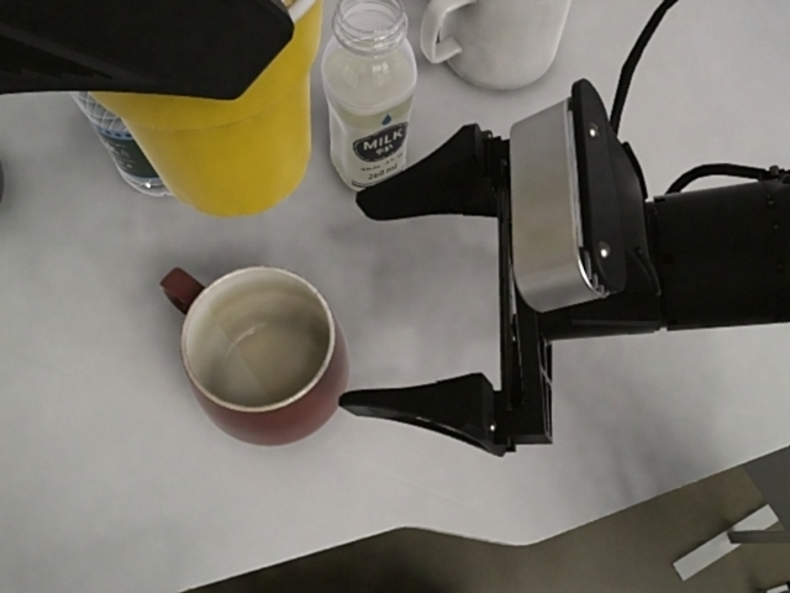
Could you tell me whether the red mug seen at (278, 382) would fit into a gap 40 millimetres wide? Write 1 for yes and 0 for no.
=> 0
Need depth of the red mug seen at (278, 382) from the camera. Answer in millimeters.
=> 400 millimetres
